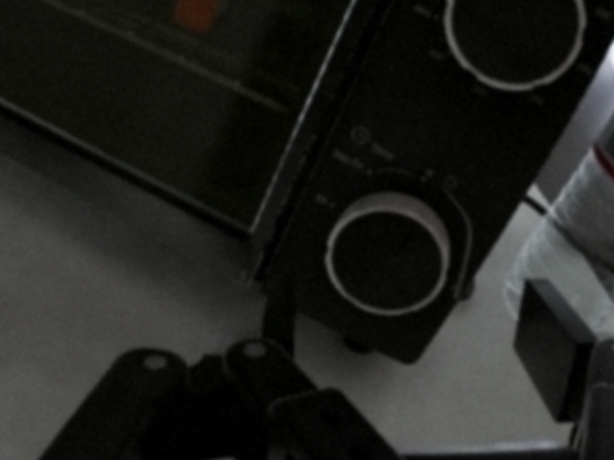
Input: Between the spot at [300, 440] and the toaster oven near [334, 58], which is further from where the shot was taken?
Output: the toaster oven near [334, 58]
Input: Between the spot at [304, 402] and the spot at [399, 191], which is further from where the shot was taken?
Output: the spot at [399, 191]
Input: Please report the distance between the lens and the spot at [382, 150].
Output: 212mm
Input: Camera distance of the spot at [459, 159]?
Output: 207mm
